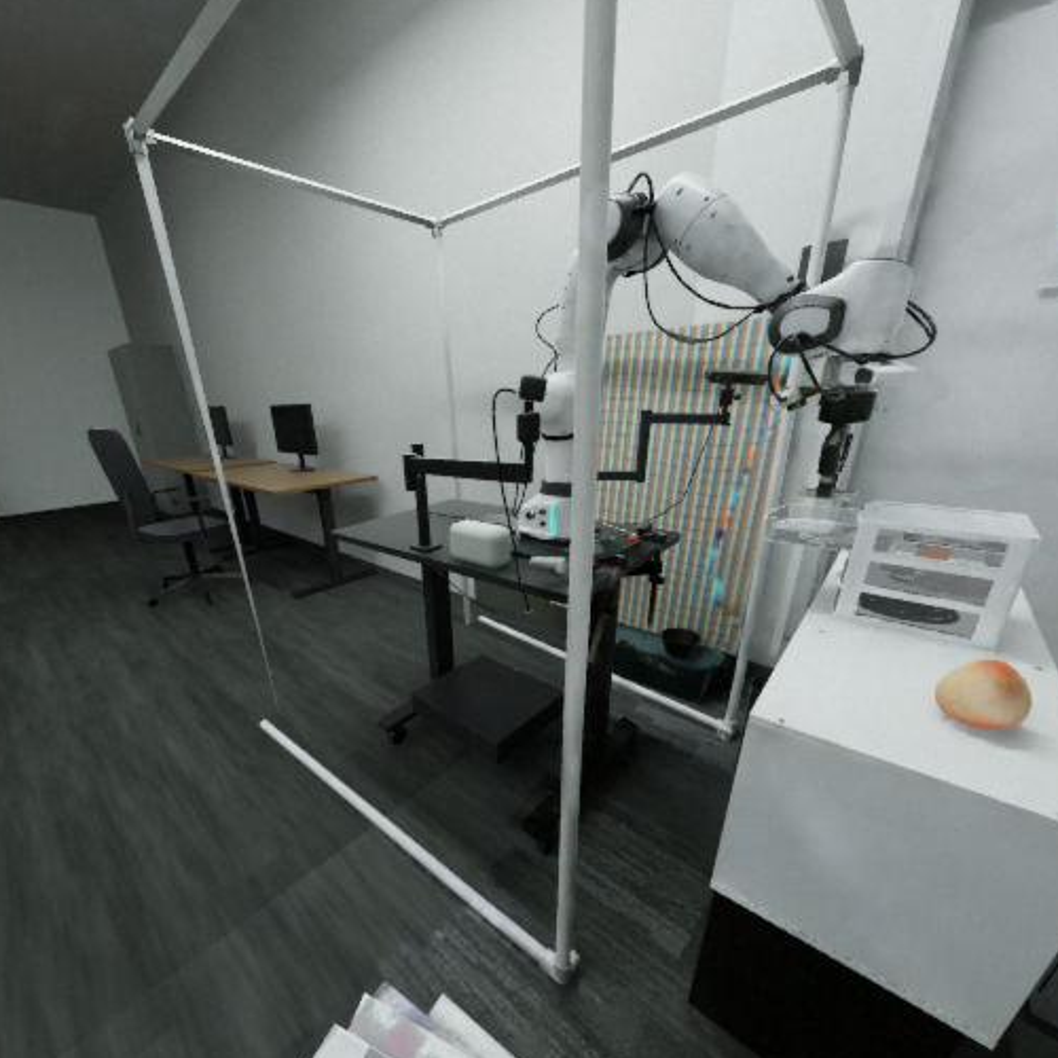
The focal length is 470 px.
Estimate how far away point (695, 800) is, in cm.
151.9
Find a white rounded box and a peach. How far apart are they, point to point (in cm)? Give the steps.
White rounded box: pixel (477, 546), depth ≈ 115.1 cm
Peach: pixel (999, 684), depth ≈ 51.7 cm
Offset across the image ≈ 61.3 cm
Depth offset = 115.1 - 51.7 = 63.4 cm
Distance = √(offset across the image² + depth offset²) = √(61.3² + 63.4²) = 88.2 cm
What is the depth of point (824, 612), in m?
0.842
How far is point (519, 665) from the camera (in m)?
2.316
